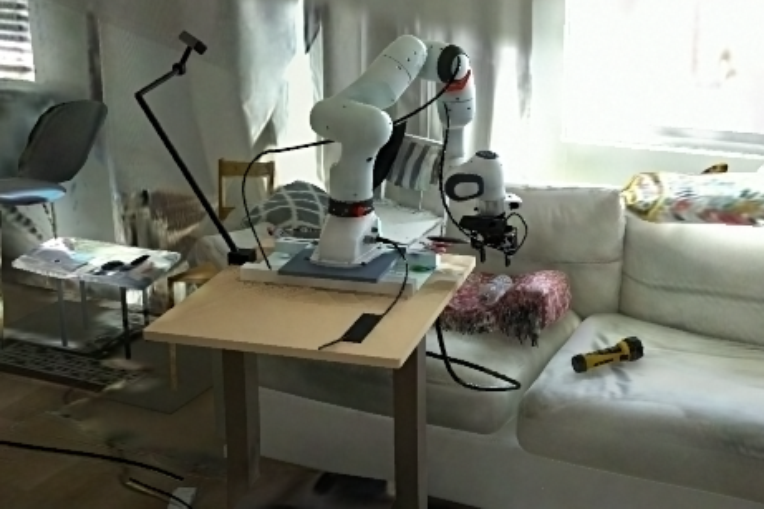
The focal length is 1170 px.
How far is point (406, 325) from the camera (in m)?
2.670
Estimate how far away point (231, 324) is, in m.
2.685
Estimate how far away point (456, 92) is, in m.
3.185
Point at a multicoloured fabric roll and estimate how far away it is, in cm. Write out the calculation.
Location: (754, 201)
Endpoints: (733, 231), (736, 172)
Size in pixels = √((736 − 733)² + (231 − 172)²) = 59 px
Physical size ≈ 17.9 cm
Distance = focal length × physical size / size in pixels = 1170 × 17.9 / 59 = 355.0 cm
